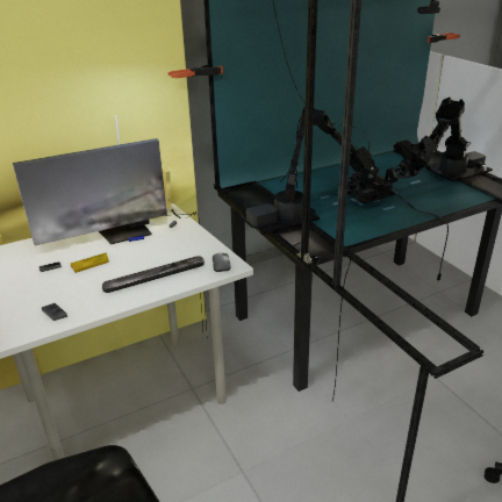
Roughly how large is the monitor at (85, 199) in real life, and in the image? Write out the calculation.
Physical span ≈ 51.7 cm
Endpoints: (24, 210), (163, 186)
Span in the image = √((163 − 24)² + (210 − 186)²) = 141 px
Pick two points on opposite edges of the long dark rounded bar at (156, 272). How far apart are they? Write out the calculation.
Physical span ≈ 37.2 cm
Endpoints: (102, 288), (204, 259)
Span in the image = √((204 − 102)² + (288 − 259)²) = 106 px
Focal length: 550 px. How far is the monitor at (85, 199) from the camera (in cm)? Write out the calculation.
Depth = focal length × physical span / span in the image = 550 × 51.7 / 141 = 201.7 cm
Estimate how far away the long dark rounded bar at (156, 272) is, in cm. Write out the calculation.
Depth = focal length × physical span / span in the image = 550 × 37.2 / 106 = 193.0 cm
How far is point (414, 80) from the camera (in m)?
2.84
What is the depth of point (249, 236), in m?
3.25
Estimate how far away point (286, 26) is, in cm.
233.6
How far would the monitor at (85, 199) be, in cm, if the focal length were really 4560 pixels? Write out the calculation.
Depth = focal length × physical span / span in the image = 4560 × 51.7 / 141 = 1672.0 cm
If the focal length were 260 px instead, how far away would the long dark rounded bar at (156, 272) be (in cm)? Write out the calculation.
Depth = focal length × physical span / span in the image = 260 × 37.2 / 106 = 91.2 cm
